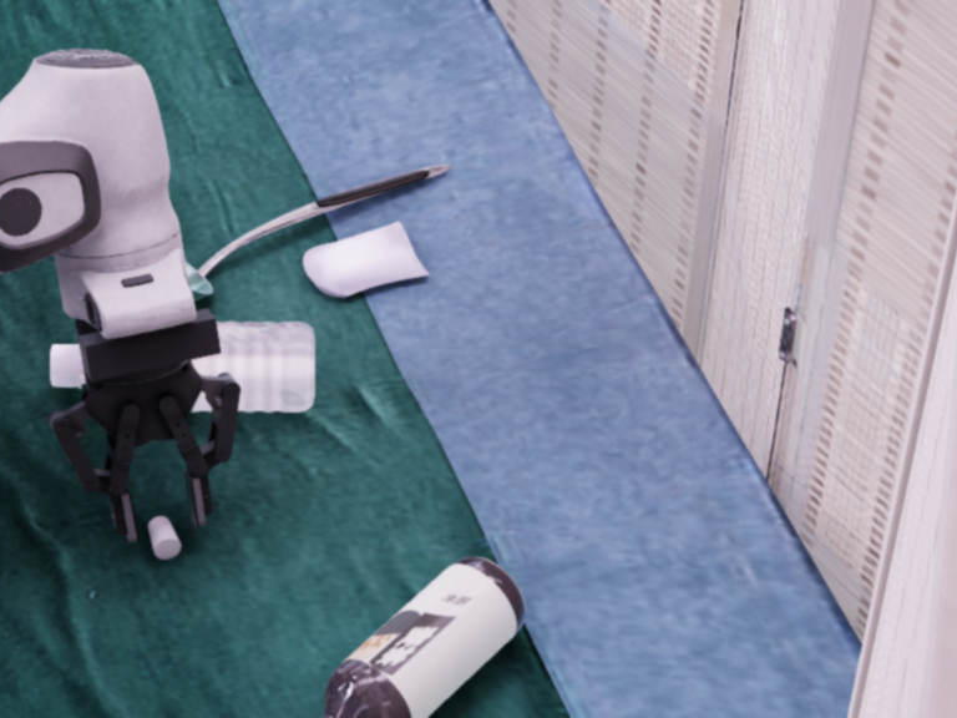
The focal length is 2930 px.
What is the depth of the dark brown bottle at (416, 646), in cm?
196.3
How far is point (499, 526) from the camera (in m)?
2.114
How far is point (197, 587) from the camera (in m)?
2.069
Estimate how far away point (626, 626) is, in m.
2.051
